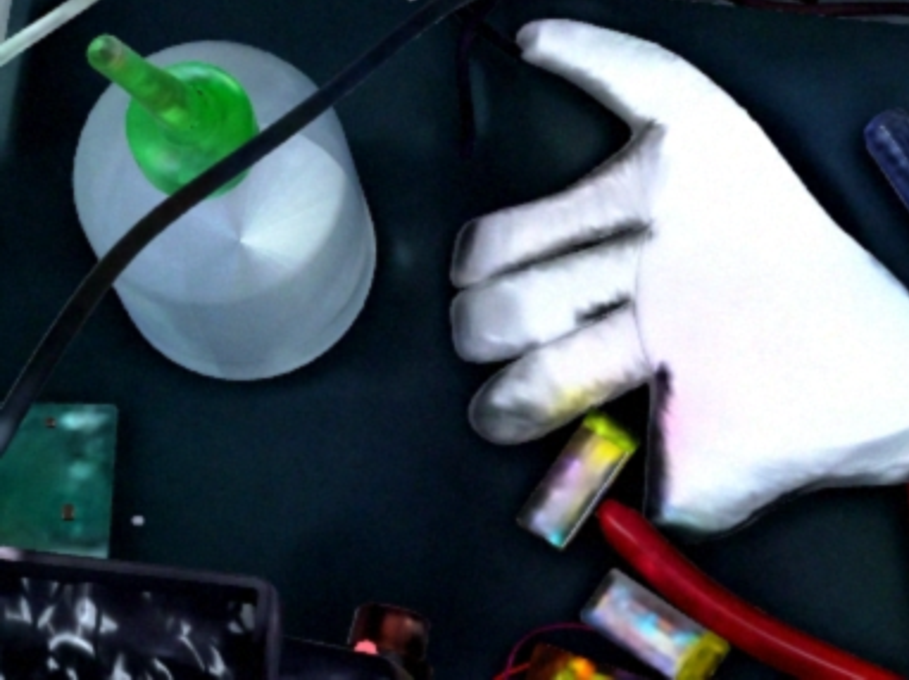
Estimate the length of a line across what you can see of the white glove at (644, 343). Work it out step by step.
Real size ≈ 9.2 cm
Edge pixels: (541, 437), (810, 192)
Size in the image = √((810 - 541)² + (437 - 192)²) = 364 px
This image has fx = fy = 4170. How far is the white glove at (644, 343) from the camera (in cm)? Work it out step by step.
Distance = focal length · real size / size in the image = 4170 · 9.2 / 364 = 105.4 cm
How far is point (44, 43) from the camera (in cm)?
107.5
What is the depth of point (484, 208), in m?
1.060
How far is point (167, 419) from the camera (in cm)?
104.7
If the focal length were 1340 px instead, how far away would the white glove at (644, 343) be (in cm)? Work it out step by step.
Distance = focal length · real size / size in the image = 1340 · 9.2 / 364 = 33.9 cm
